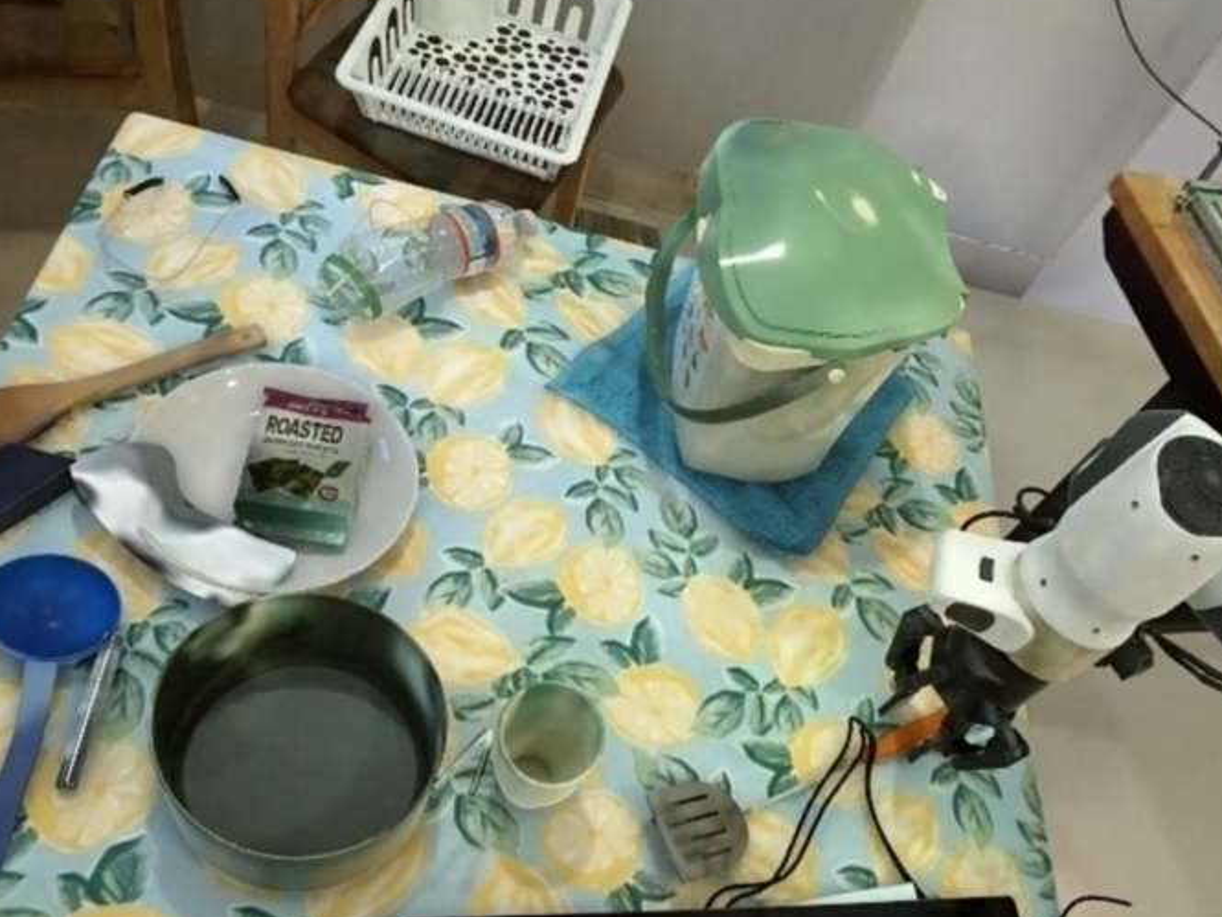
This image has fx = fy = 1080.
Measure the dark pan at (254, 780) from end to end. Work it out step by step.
Physical span ≈ 18.4 cm
Edge pixels: (178, 826), (422, 647)
Apparent span = √((422 − 178)² + (826 − 647)²) = 303 px
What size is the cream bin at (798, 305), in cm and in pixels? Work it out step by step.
Physical span ≈ 32.4 cm
Edge pixels: (714, 474), (880, 143)
Apparent span = √((880 − 714)² + (474 − 143)²) = 370 px
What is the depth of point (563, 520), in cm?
93.8
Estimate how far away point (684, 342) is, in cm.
100.8
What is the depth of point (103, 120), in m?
2.059
